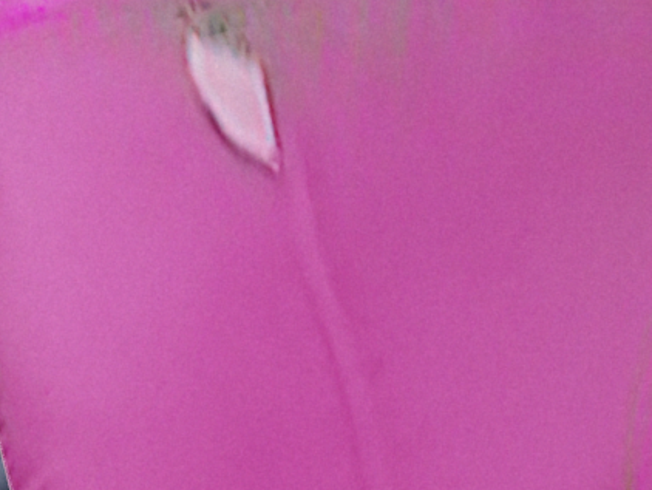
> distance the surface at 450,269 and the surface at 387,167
44 millimetres.
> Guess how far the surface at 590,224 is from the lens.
1219 millimetres.
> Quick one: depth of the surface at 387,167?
1183 millimetres.
